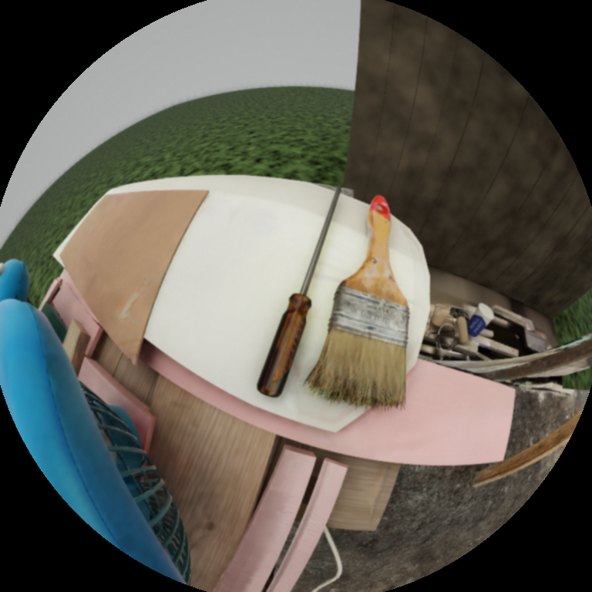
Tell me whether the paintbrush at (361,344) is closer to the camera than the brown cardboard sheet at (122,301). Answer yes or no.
yes
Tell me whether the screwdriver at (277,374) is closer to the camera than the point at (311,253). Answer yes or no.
yes
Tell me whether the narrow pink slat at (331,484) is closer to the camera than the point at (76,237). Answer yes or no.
yes
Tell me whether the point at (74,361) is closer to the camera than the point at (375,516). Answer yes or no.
no
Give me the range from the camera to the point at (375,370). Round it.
14 centimetres
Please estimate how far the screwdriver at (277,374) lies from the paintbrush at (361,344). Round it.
6 centimetres
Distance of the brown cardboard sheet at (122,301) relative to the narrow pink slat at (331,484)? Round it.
26 centimetres
